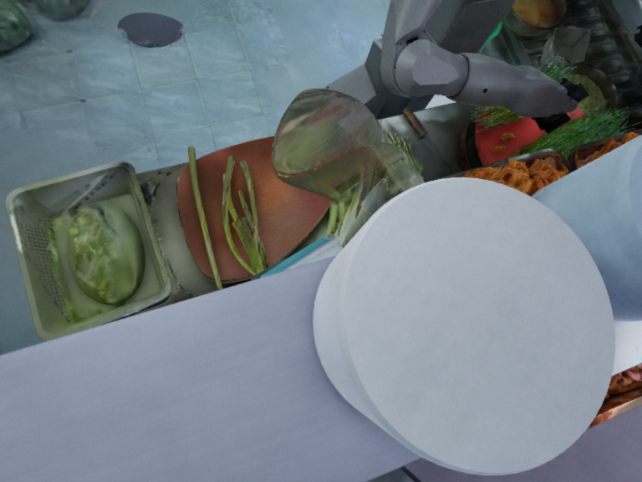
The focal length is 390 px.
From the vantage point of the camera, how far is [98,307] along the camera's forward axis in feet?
3.427

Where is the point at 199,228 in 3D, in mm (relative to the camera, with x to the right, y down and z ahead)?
(-341, -34, 1086)

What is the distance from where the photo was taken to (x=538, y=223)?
1.285 feet

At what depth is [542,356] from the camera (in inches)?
14.10

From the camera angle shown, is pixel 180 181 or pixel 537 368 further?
pixel 180 181

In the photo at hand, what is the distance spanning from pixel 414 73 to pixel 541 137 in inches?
26.89

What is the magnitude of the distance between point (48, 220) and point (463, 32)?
51.16 inches

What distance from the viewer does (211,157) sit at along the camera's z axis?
114.1 centimetres

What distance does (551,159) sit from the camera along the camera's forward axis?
95.9 cm

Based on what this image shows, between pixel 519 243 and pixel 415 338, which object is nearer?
pixel 415 338

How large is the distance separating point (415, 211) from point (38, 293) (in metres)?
0.977

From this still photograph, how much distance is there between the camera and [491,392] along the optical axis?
0.343 metres

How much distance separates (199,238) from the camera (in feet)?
3.541

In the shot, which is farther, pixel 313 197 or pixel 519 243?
pixel 313 197

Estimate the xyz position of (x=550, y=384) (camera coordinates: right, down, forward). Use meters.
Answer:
(0.209, 0.131, 0.353)

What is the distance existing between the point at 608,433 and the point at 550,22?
2.217 m

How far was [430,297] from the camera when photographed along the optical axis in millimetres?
356
